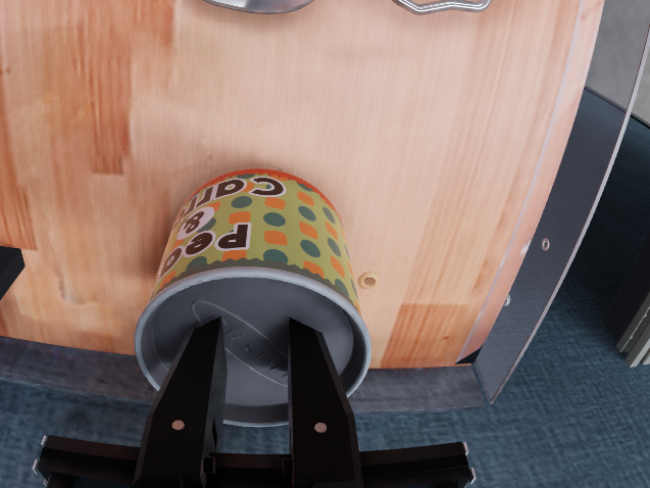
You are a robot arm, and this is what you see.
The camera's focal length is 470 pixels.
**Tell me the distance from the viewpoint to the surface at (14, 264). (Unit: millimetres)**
167 millimeters

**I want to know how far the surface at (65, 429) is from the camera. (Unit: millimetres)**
173 millimeters

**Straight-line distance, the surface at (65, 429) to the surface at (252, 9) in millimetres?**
185 millimeters

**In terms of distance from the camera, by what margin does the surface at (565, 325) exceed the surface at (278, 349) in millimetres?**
137 millimeters

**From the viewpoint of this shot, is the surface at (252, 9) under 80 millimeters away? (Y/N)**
N

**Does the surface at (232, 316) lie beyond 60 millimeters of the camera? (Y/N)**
Y

